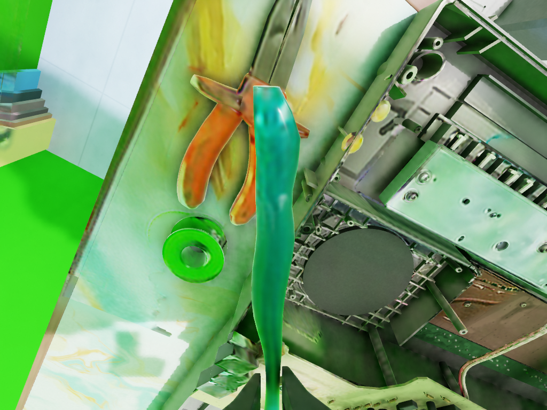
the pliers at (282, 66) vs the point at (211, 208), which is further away The point at (211, 208).
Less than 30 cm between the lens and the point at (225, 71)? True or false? True.
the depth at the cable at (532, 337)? 17.7 cm.
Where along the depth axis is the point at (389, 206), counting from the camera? 18.3 cm.
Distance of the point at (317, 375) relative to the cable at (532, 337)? 14.1 cm.
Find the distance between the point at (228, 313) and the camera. 26.8 cm.
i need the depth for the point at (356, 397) 21.5 cm.
